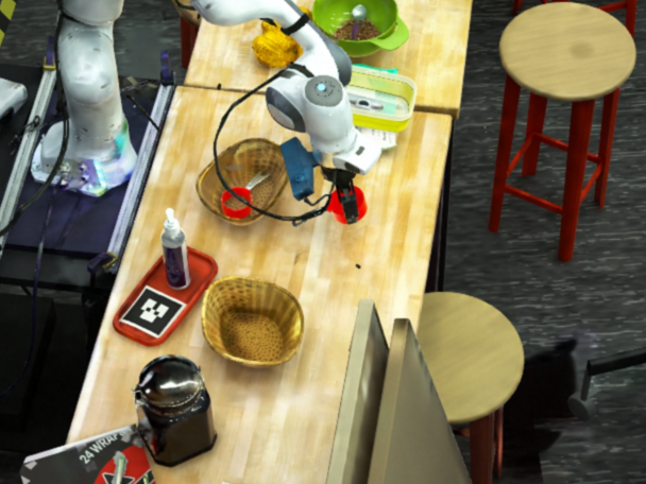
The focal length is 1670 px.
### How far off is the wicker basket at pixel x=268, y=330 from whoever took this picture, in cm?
320 cm

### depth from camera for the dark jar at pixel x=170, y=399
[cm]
289 cm

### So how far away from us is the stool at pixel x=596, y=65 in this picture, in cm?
408 cm

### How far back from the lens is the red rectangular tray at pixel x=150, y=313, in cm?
322 cm

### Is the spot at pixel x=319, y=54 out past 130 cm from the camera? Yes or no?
yes

